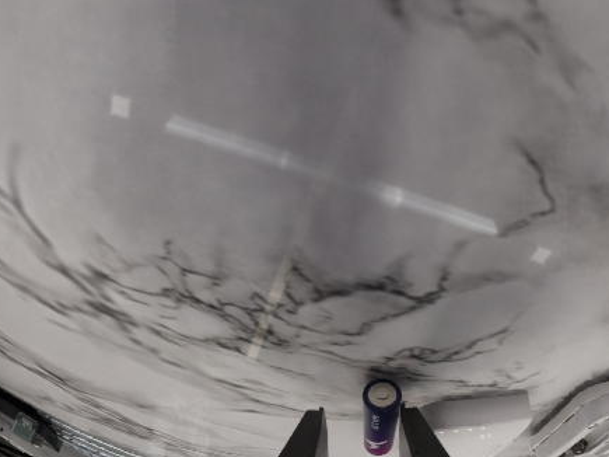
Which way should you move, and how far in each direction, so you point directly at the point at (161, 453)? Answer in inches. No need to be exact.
Left by 5 inches, down by 4 inches
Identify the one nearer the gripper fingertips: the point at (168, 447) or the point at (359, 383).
The point at (359, 383)
